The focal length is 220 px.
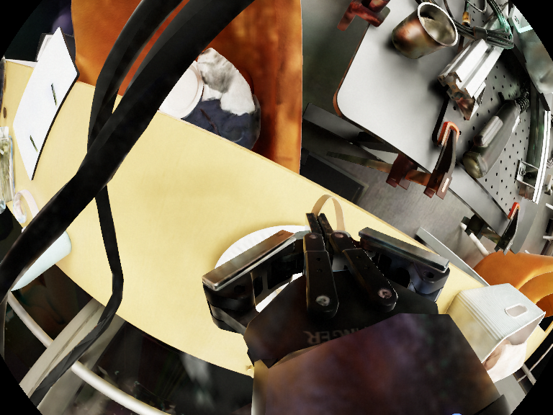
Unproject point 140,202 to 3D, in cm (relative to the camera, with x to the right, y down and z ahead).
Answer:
(-20.1, -0.8, 27.6)

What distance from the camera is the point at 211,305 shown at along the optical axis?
0.087m

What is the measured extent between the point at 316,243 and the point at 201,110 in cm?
47.1

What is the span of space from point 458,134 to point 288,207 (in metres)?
0.259

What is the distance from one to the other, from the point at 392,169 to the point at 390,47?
0.195 meters

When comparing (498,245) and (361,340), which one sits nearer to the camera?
(361,340)

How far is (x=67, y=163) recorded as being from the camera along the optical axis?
10.17 inches

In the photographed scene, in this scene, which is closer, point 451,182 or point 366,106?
point 366,106

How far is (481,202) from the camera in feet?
0.831

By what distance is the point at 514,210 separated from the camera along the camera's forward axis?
0.762ft

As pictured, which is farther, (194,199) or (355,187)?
(355,187)

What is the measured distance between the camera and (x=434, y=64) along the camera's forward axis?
196mm

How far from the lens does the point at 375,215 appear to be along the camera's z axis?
1.034 meters

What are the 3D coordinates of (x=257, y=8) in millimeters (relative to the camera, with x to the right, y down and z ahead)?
(-31, -328, 247)

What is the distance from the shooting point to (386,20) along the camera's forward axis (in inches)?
7.19

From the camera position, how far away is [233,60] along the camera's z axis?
19.89 inches

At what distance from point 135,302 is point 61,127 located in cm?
37.8
